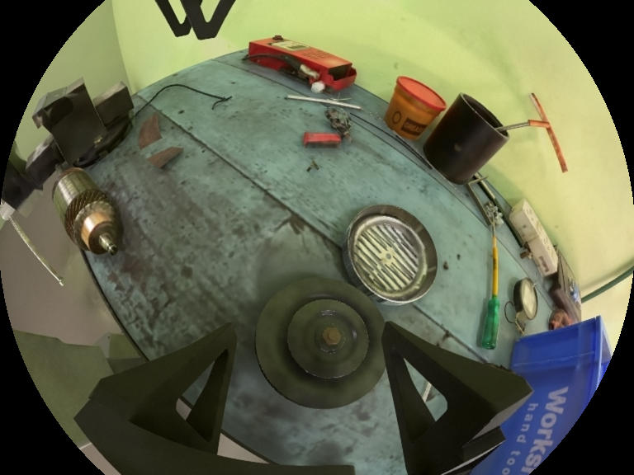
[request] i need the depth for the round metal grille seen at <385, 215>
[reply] The round metal grille seen at <385, 215> lies at roughly 10.4 in from the camera.
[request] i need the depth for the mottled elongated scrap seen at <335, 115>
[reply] The mottled elongated scrap seen at <335, 115> lies at roughly 13.4 in from the camera.
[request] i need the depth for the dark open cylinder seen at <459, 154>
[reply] The dark open cylinder seen at <459, 154> lies at roughly 11.7 in from the camera.
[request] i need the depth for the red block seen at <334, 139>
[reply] The red block seen at <334, 139> lies at roughly 11.8 in from the camera.
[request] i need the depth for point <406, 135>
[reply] Point <406, 135> lies at roughly 14.4 in from the camera.
